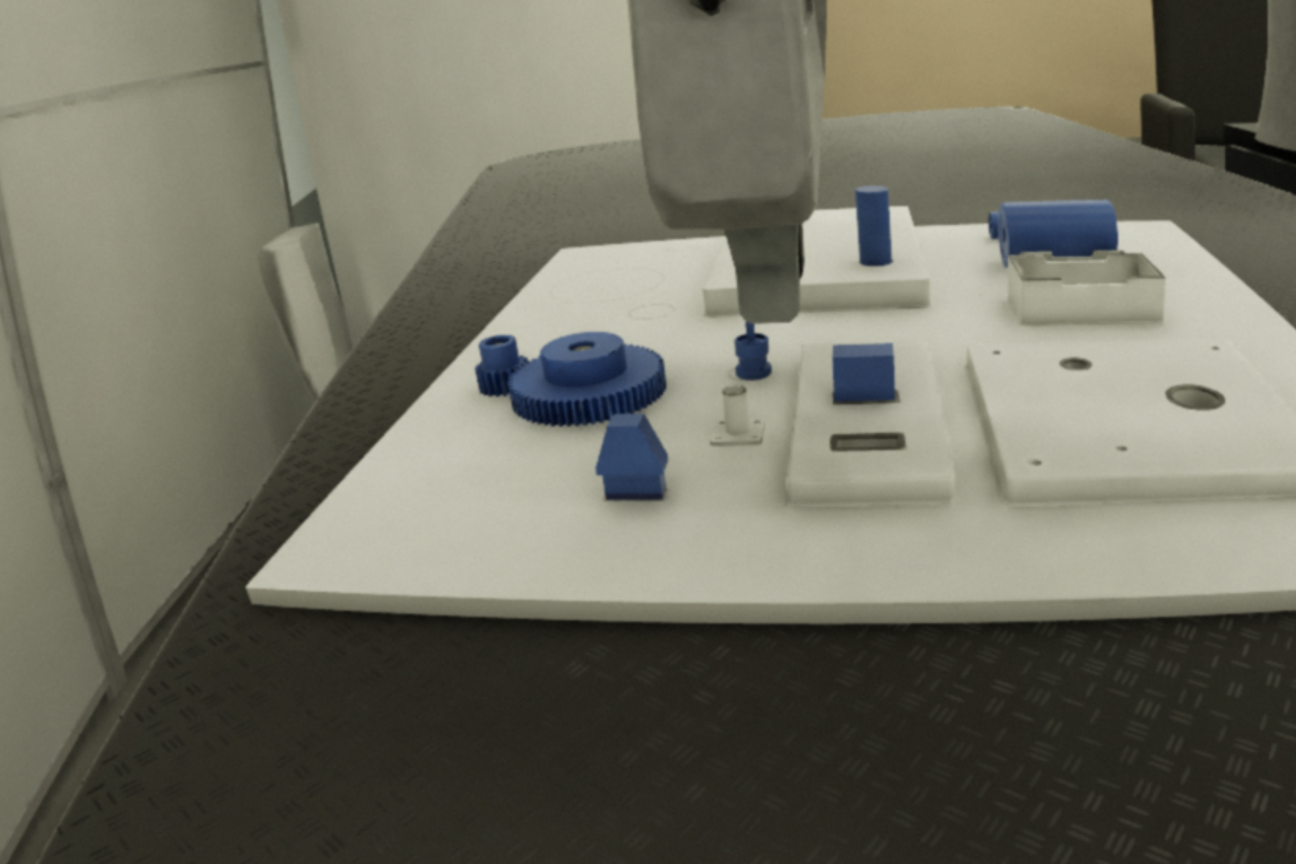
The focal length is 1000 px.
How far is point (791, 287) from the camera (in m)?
0.28
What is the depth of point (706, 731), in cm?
21.9
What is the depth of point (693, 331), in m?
0.44
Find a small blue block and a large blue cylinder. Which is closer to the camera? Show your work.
Small blue block: at (636, 468), depth ≈ 30.3 cm
Large blue cylinder: at (1076, 238), depth ≈ 43.3 cm
Comparison: 30.3 < 43.3
Closer: small blue block
